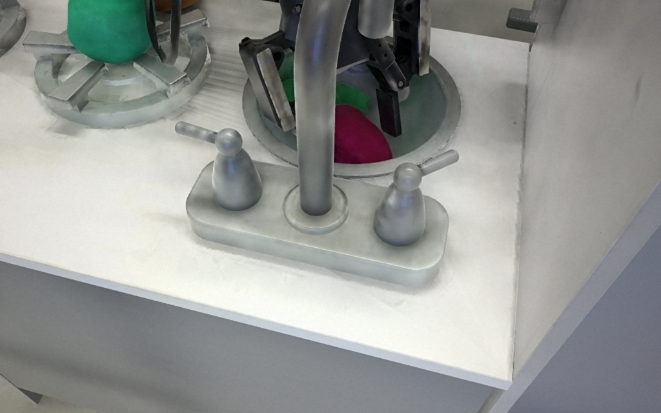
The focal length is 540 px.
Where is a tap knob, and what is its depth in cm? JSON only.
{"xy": [239, 178], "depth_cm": 30.8}
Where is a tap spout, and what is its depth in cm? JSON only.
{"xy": [319, 38], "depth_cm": 22.9}
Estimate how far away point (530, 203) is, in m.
0.327
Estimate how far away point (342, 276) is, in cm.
31.6
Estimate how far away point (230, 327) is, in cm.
34.0
